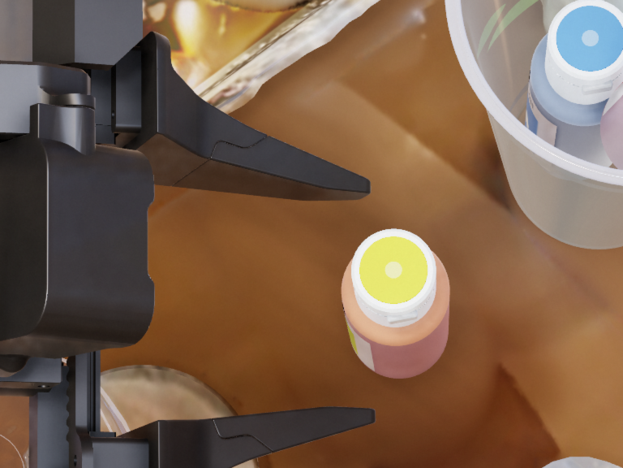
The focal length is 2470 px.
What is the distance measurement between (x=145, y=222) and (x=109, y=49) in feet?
0.231

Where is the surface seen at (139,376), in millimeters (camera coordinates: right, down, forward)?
(-51, 42, 732)

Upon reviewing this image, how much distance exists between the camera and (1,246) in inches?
23.09

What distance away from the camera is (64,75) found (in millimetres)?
593

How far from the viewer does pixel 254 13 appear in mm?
750

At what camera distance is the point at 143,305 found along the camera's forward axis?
1.924ft

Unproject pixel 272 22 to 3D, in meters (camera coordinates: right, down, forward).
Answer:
(-0.012, -0.064, 0.749)

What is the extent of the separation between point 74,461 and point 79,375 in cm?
2.2

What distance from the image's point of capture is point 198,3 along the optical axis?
0.751m

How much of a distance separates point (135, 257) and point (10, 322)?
3.3cm

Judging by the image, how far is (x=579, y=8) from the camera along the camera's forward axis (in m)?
0.639

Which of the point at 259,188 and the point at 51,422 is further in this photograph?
the point at 259,188

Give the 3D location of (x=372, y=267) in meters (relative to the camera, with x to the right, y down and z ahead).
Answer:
(0.016, 0.009, 0.634)

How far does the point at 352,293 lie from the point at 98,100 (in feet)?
0.280

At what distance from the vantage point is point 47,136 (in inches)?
22.86

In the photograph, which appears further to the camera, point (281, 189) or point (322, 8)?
point (322, 8)

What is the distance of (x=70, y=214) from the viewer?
57.7 cm

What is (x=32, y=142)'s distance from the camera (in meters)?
0.581

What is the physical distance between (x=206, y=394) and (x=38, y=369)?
0.117 meters

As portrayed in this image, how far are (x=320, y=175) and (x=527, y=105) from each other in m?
0.065

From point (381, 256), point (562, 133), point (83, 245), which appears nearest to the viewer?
point (83, 245)

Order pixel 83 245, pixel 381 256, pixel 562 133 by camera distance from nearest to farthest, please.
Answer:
pixel 83 245, pixel 381 256, pixel 562 133

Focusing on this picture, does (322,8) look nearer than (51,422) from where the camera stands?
No
